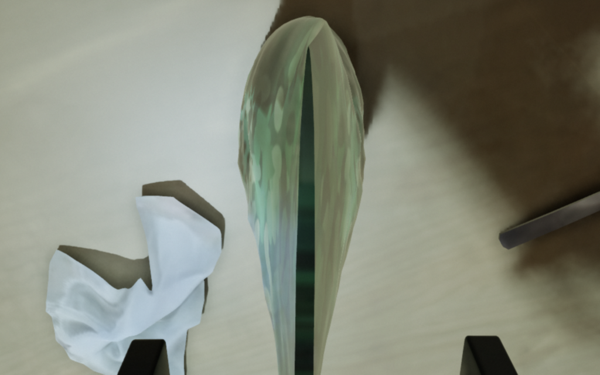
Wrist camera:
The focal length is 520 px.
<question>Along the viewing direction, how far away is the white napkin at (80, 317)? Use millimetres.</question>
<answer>Looks like 337 millimetres.</answer>
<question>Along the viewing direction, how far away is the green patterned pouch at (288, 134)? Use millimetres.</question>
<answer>Looks like 144 millimetres.</answer>
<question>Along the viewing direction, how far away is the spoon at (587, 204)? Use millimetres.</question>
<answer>Looks like 309 millimetres.</answer>
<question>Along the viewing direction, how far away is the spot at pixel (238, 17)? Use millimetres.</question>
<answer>Looks like 273 millimetres.</answer>
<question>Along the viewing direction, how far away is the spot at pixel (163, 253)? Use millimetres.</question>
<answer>Looks like 316 millimetres.</answer>
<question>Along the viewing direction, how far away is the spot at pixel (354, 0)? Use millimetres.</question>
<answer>Looks like 270 millimetres.</answer>
